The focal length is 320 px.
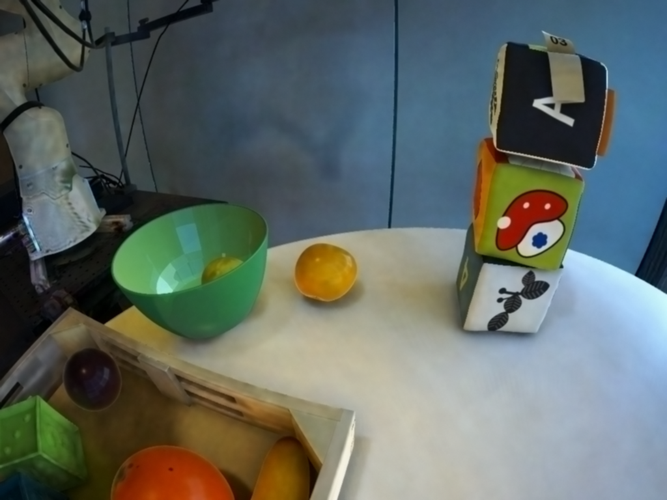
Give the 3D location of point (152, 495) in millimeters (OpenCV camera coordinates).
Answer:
(-84, 113, 100)

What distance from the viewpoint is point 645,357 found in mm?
212

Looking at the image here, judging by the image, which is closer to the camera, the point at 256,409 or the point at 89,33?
the point at 256,409

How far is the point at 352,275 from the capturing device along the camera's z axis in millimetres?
303

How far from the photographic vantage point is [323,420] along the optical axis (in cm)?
16.1

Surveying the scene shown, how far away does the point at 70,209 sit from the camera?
411 mm

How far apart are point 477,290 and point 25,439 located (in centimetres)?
37.1

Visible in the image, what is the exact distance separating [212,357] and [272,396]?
4.52 inches

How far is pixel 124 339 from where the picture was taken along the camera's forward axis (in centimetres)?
20.7

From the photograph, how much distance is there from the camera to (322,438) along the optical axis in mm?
152

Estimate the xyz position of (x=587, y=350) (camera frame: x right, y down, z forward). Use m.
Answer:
(0.254, 0.101, 0.239)

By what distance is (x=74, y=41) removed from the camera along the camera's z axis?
1.035ft

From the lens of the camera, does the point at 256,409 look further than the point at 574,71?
Yes

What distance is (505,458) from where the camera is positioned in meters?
0.17

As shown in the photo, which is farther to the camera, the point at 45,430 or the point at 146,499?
the point at 45,430

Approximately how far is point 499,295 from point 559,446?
0.14 m

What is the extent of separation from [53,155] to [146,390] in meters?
0.42

